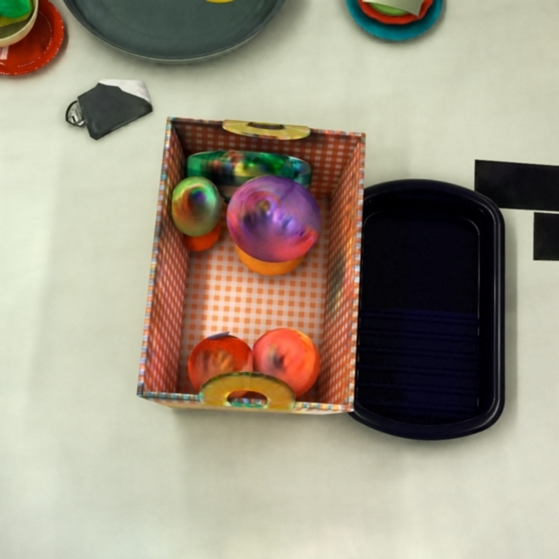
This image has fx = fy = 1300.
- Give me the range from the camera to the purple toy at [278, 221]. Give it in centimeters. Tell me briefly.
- Approximately 111 cm.
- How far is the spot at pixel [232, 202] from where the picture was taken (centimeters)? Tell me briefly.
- It's about 113 cm away.
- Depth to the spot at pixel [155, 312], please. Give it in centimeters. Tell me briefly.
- It's about 112 cm away.
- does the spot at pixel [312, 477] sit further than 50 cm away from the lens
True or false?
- True
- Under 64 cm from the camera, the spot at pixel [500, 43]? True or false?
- False
